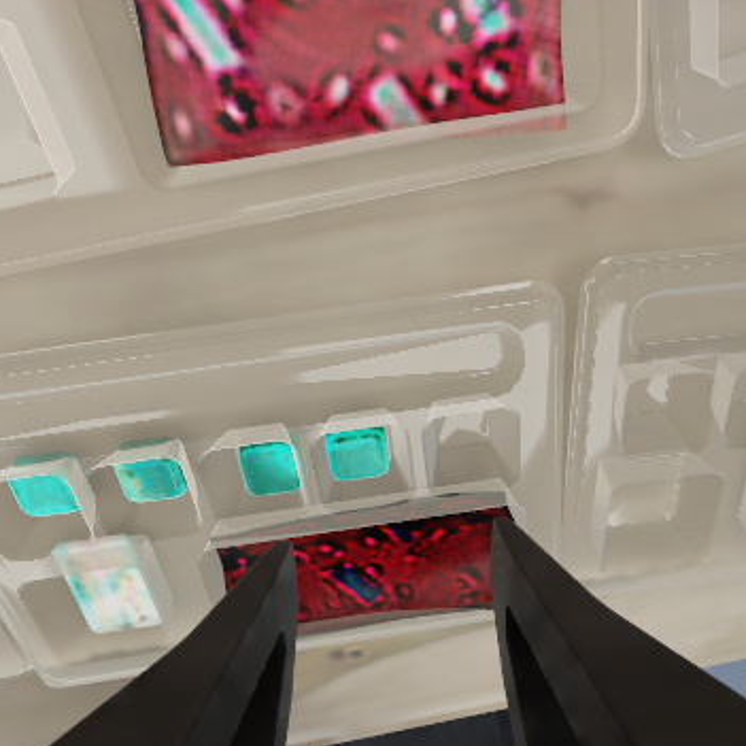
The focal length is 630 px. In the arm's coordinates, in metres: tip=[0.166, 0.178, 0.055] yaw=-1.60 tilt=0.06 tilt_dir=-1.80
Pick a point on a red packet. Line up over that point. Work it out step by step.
Red packet: at (364, 7)
Spot straight below the gripper: (379, 416)
Error right in the picture ≈ 0.000 m
Error up in the picture ≈ 0.086 m
Picture right, in the arm's axes = (cos(yaw), sin(yaw)) = (cos(-1.60), sin(-1.60)) = (-0.029, -1.000)
Picture up, in the arm's axes = (-sin(yaw), cos(yaw)) = (1.000, -0.029)
Move = error right × picture right + error up × picture up = 0.000 × (-0.029, -1.000) + 0.086 × (1.000, -0.029) = (0.086, -0.002) m
Target = tip + move = (0.166, 0.178) + (0.086, -0.002) = (0.252, 0.176) m
Distance to move = √(0.086² + (-0.002)²) = 0.086 m
Lined up before moving (within 0.02 m)? 0.086 ≥ 0.02, so no
